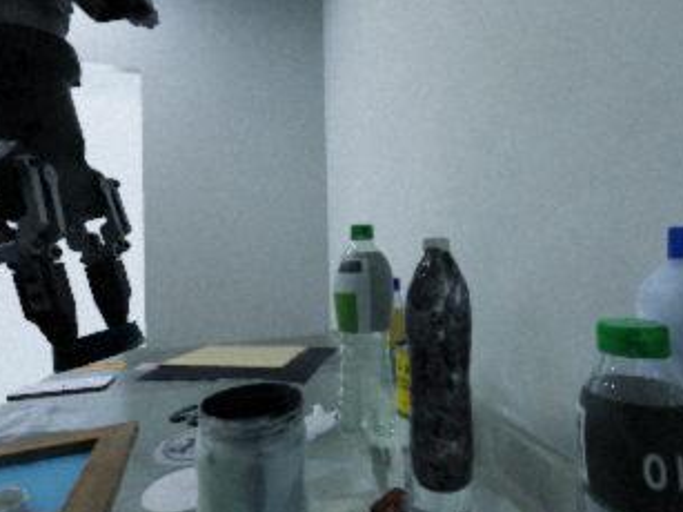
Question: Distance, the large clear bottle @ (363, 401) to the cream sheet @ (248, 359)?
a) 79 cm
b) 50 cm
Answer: b) 50 cm

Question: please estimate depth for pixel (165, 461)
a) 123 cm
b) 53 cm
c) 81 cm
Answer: b) 53 cm

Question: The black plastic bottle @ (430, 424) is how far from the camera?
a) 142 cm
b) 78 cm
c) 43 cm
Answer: c) 43 cm

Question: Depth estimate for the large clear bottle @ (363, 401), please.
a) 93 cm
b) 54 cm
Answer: b) 54 cm

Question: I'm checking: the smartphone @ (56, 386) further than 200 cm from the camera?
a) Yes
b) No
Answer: b) No

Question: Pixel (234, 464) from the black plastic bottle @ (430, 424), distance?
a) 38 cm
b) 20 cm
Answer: b) 20 cm

